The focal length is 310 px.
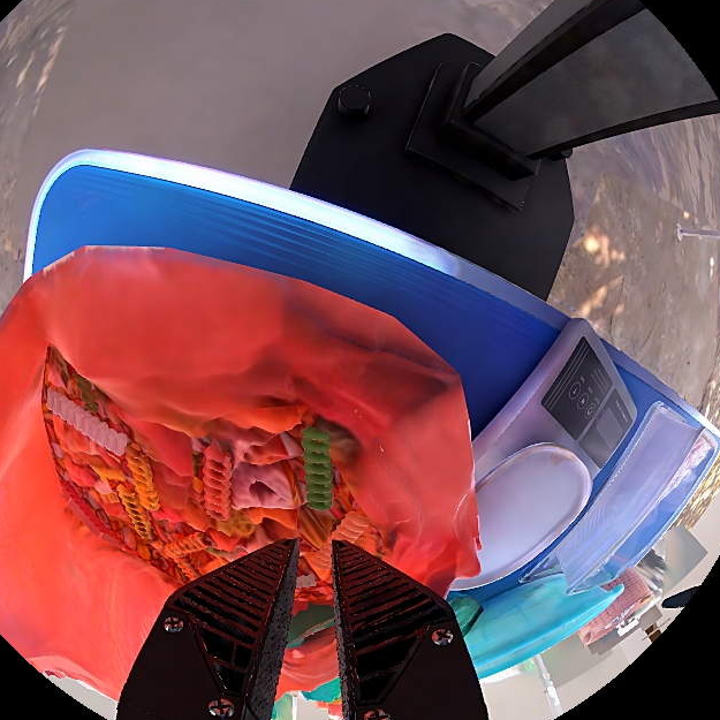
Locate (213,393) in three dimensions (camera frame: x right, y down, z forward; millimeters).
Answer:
(-54, 13, 106)

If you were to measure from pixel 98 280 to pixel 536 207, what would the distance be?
69.6cm

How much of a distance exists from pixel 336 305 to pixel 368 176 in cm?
47.4

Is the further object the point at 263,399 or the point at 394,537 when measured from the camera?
the point at 394,537

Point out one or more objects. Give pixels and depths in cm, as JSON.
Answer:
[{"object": "red plastic bag", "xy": [211, 324], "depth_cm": 9.0}, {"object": "green snack stick", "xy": [319, 490], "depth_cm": 13.7}]

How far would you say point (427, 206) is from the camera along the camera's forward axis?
504 mm

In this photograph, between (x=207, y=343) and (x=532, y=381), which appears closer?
(x=207, y=343)

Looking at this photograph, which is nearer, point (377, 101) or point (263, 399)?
point (263, 399)

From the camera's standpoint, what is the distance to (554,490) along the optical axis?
0.662ft

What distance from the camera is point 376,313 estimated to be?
4.55 inches

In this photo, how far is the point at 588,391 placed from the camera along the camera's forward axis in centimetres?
18.9

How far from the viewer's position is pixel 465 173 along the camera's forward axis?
45.9 centimetres

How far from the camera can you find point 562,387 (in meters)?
0.182

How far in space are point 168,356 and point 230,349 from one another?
0.83 inches

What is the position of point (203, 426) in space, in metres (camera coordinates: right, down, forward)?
(-0.070, 0.032, 0.125)

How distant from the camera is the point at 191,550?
0.155 m

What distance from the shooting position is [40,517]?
0.287 ft

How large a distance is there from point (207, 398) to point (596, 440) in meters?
0.283
